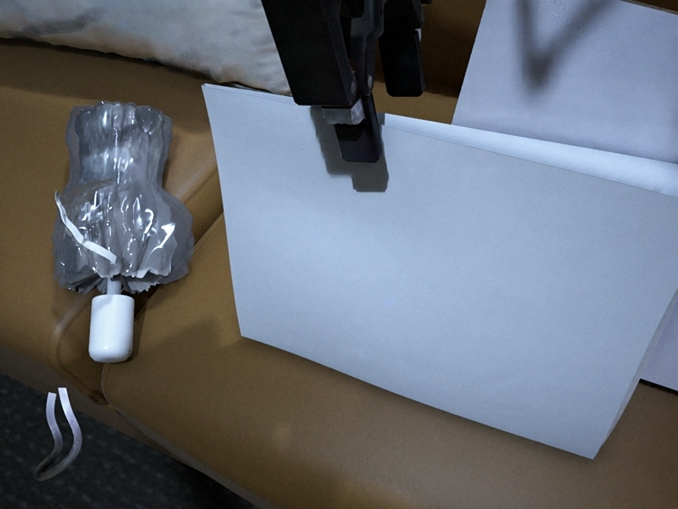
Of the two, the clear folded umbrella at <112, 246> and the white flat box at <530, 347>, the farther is the clear folded umbrella.
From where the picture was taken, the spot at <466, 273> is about 37cm away.
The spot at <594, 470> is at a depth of 44cm.
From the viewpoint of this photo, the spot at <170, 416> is 52cm away.
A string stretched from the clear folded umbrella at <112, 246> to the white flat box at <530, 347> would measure 36cm.
